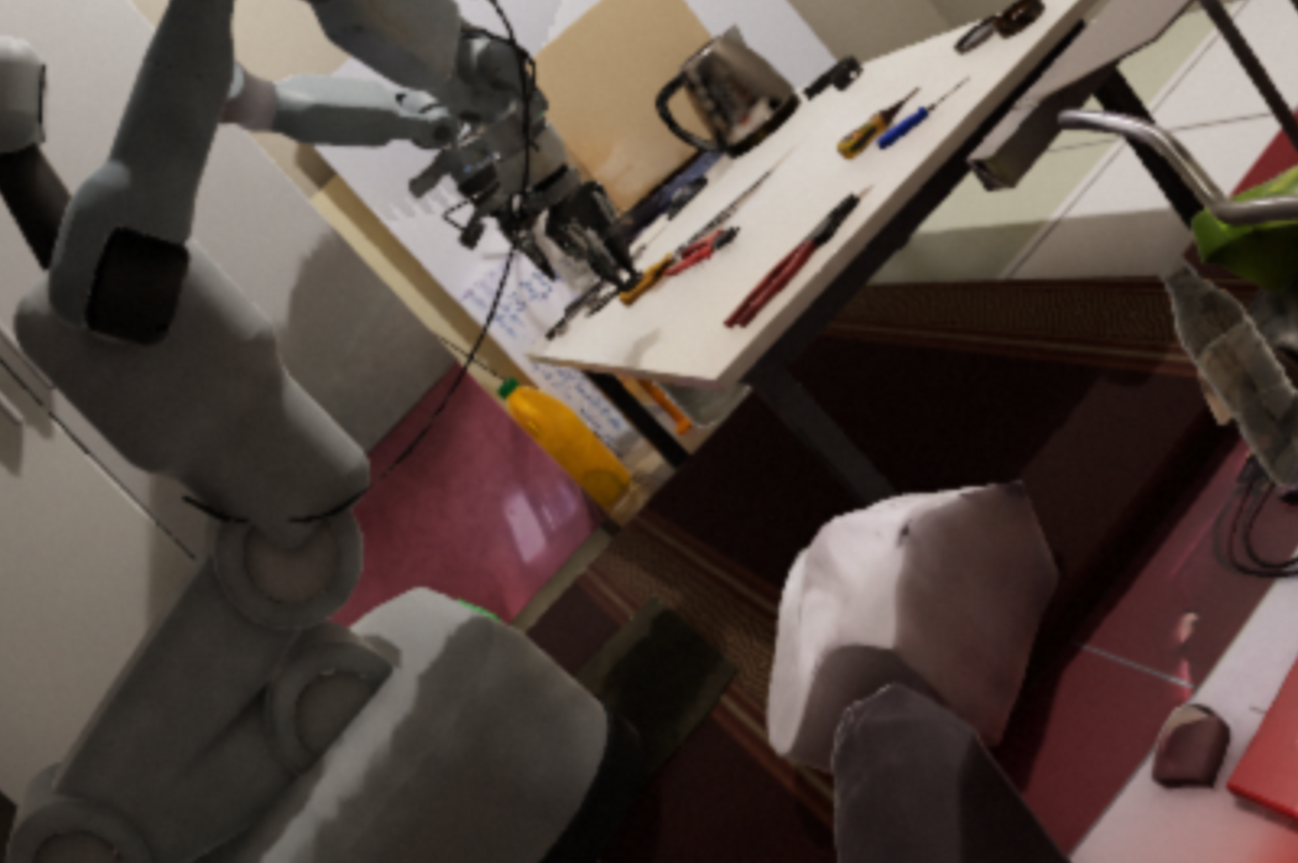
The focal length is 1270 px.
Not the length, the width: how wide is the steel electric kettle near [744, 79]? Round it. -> about 0.2 m
